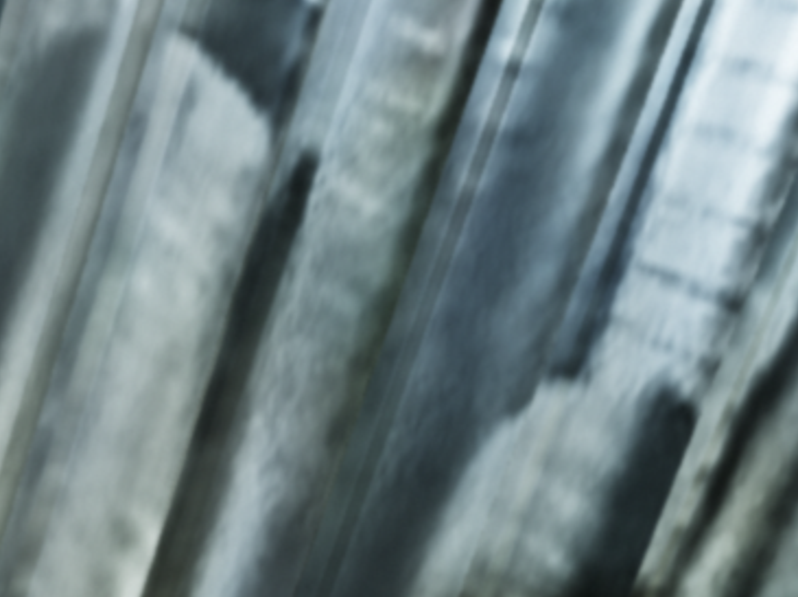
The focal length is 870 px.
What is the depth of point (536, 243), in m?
0.12
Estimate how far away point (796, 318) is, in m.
0.12
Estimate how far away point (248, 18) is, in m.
0.13
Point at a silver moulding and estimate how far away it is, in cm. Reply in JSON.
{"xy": [186, 217], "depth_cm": 13.1}
